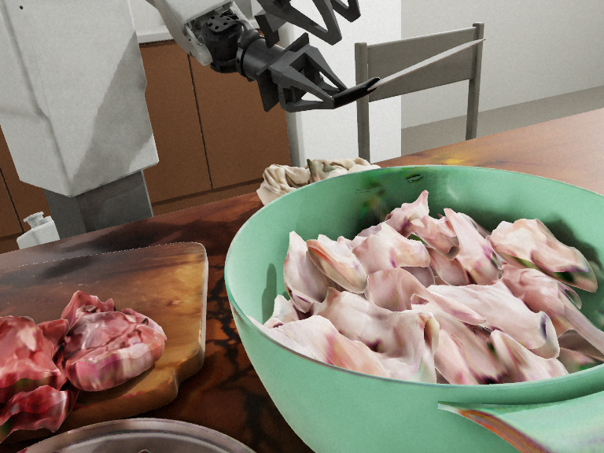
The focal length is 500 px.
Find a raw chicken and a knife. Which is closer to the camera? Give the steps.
Raw chicken: at (330, 265), depth ≈ 35.4 cm
Knife: at (347, 96), depth ≈ 61.6 cm
Compare the depths: 35.4 < 61.6
Closer: raw chicken
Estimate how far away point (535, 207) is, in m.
0.414
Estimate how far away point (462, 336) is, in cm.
32.8
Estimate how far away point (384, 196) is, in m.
0.462
